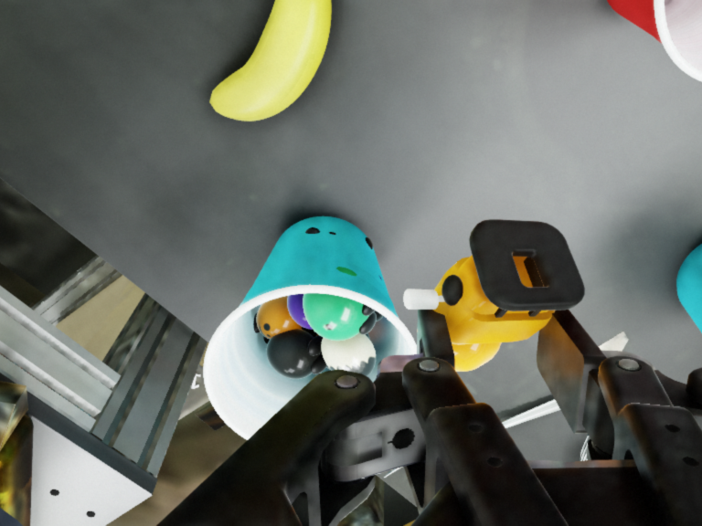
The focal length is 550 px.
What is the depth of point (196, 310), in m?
0.36
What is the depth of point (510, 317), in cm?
15.4
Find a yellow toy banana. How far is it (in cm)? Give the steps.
Position in the image: (295, 24)
Edge pixels: (257, 44), (310, 81)
Size in pixels = sqrt((310 - 257)^2 + (81 - 44)^2) = 65 px
Physical size: about 3.0 cm
Depth = focal length * physical size / size in pixels = 550 * 3.0 / 65 = 25.4 cm
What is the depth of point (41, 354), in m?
0.32
